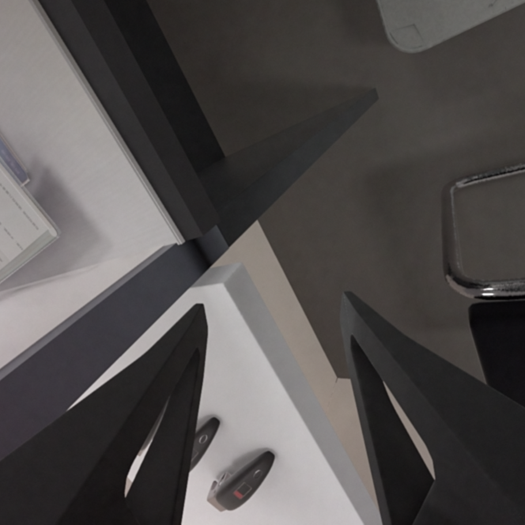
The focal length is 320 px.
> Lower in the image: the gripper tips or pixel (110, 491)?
In the image, pixel (110, 491) appears lower than the gripper tips.
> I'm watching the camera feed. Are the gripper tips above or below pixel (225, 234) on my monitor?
In the picture, the gripper tips are below pixel (225, 234).
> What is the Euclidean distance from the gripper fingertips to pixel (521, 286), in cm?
I estimate 43.2 centimetres.
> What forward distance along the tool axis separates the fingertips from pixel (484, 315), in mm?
About 216 millimetres, forward only.
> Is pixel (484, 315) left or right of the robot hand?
Right, no doubt.
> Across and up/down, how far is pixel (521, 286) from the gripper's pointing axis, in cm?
You'd move 32.3 centimetres right and 18.2 centimetres down.
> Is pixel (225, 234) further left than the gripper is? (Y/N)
Y.
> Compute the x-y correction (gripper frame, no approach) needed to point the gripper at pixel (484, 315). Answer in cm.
It's 28.6 centimetres right and 22.5 centimetres down.
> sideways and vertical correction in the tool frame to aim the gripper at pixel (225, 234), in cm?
You'd move 3.3 centimetres left and 3.7 centimetres down.
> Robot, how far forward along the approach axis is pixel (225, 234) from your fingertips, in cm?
It's 11.6 centimetres.
